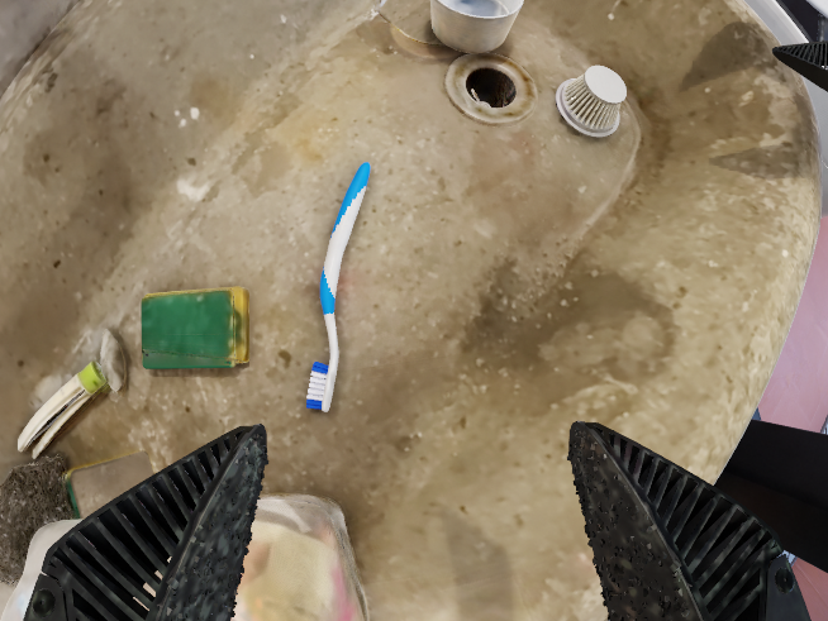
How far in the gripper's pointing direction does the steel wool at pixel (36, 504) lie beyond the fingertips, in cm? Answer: Approx. 4.5 cm
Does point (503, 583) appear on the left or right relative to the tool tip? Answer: Right
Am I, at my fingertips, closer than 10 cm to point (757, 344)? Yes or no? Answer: No
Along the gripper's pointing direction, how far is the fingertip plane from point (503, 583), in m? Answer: Approx. 0.012 m
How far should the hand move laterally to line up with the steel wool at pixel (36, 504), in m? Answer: Left 0.324 m
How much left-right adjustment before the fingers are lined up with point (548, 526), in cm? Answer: Right 8.5 cm
